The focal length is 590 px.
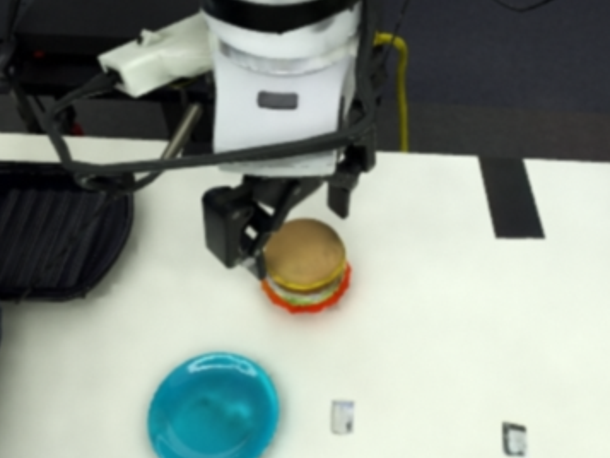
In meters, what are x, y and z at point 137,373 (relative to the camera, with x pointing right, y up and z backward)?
(-0.135, -0.118, -0.493)

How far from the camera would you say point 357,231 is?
0.575m

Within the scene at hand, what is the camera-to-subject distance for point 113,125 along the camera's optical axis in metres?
1.826

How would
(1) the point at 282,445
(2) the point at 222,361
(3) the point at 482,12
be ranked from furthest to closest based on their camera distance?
(3) the point at 482,12 → (2) the point at 222,361 → (1) the point at 282,445

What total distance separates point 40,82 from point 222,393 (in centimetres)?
43.4

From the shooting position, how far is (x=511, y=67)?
197.2 cm

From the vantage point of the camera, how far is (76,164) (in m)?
0.292

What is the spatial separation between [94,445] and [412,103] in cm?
159.9

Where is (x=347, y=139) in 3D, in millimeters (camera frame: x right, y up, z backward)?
(21, 44, -288)

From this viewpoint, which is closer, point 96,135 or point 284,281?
point 284,281

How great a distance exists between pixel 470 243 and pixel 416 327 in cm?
11.0

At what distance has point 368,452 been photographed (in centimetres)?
44.6

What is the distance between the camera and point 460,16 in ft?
7.096

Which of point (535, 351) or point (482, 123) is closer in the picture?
point (535, 351)

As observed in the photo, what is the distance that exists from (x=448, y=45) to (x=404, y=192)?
1.624 meters

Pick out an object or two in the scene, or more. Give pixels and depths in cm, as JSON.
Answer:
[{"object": "small blue plate", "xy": [209, 404], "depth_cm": 46.9}]

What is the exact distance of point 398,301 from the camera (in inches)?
20.70

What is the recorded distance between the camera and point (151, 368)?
495 millimetres
